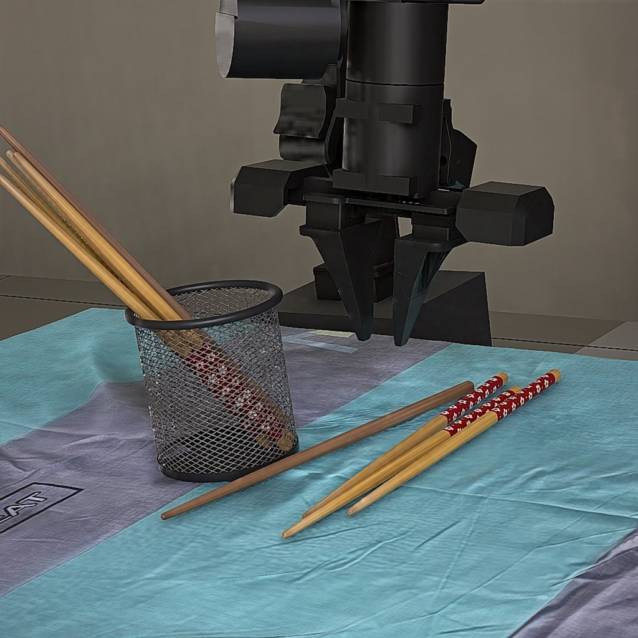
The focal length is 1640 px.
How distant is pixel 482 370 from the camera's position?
108.9cm

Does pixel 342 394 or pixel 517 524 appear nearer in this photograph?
pixel 517 524

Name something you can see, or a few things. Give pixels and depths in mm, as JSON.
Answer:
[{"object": "plain brown chopstick", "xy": [220, 491], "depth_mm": 909}, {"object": "black mesh cup", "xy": [235, 458], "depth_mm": 936}, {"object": "wooden chopstick", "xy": [113, 259], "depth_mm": 922}]

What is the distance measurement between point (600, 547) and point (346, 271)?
0.252 metres

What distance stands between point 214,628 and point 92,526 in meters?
0.166

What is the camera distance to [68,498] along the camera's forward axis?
37.26 inches

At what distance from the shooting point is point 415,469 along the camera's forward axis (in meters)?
0.906

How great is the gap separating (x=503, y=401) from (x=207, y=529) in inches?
8.72

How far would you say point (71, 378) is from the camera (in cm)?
118.0

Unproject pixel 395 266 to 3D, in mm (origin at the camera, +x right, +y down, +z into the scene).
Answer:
(44, -30, 946)

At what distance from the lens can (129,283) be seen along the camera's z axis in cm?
93.7

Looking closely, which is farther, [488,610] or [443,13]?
[443,13]

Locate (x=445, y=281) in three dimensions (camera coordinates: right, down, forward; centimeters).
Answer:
(10.4, -3.0, 134.0)

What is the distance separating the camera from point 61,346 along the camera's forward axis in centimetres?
127.7

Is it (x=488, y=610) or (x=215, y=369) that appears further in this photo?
(x=215, y=369)

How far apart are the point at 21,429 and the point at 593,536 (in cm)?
43.5

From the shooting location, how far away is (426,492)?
88.6cm

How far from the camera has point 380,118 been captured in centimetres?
92.9
